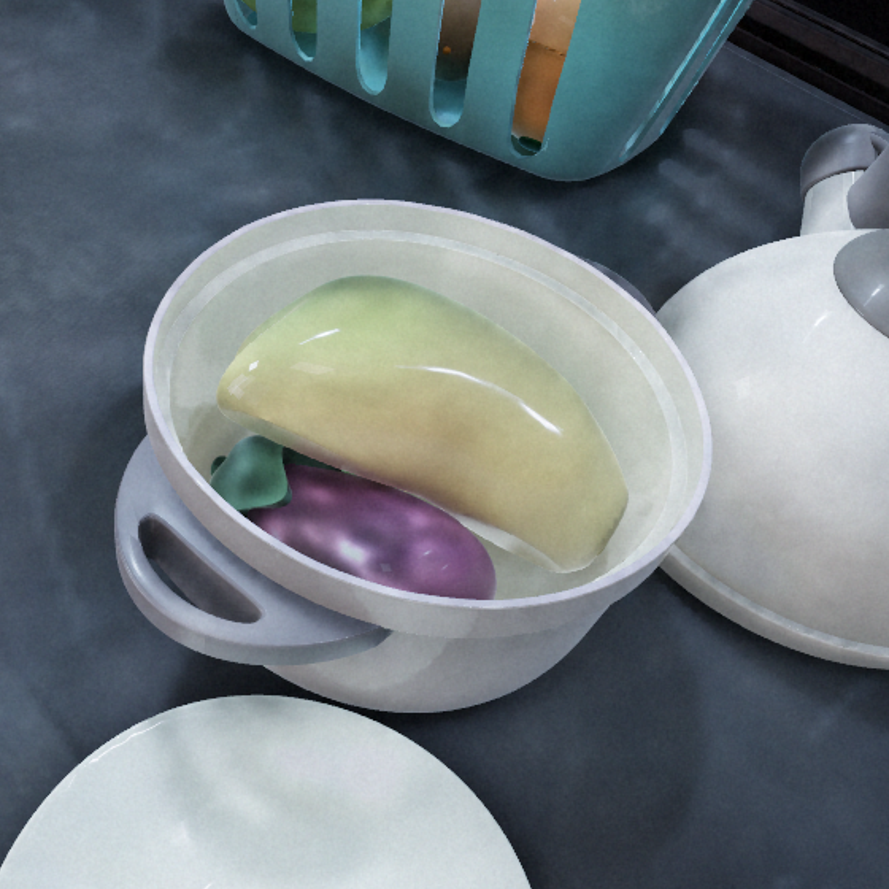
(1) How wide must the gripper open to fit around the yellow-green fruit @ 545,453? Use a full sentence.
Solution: A grasp on the yellow-green fruit @ 545,453 requires a jaw opening of about 4.0 centimetres.
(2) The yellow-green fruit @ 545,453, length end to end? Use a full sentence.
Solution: The length of the yellow-green fruit @ 545,453 is about 8.6 centimetres.
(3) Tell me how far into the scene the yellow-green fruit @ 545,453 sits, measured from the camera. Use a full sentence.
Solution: The yellow-green fruit @ 545,453 is at a depth of 18.4 centimetres.
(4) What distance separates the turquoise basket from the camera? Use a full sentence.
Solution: Looking through the camera, the turquoise basket is about 28.4 centimetres away.
